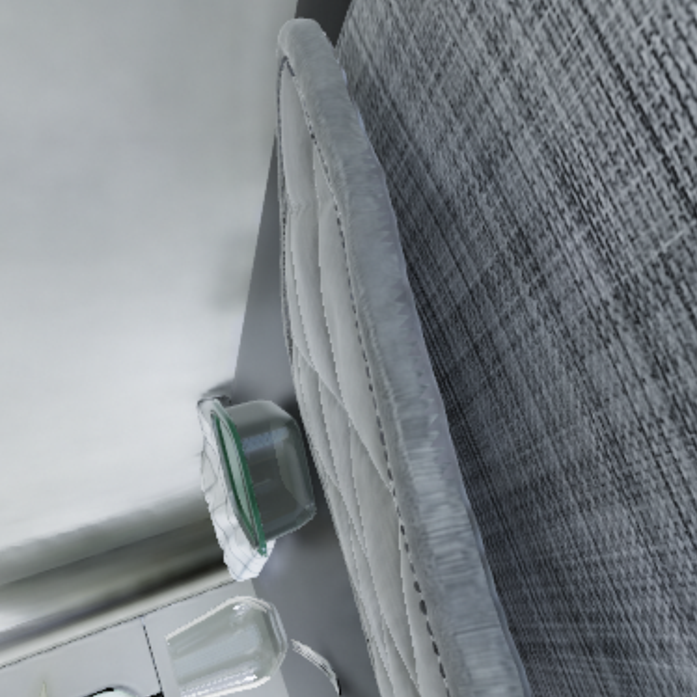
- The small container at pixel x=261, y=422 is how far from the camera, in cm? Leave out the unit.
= 35.6
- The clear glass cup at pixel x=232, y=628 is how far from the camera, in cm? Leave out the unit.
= 57.2
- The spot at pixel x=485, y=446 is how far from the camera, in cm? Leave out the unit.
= 17.0
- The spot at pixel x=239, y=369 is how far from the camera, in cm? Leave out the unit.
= 49.2
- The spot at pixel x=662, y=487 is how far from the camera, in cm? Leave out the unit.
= 11.0
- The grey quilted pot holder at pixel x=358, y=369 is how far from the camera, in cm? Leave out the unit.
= 11.0
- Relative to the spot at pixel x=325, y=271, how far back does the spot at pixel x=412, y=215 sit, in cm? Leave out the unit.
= 4.4
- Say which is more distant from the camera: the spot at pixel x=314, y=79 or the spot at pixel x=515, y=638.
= spot at pixel x=515, y=638
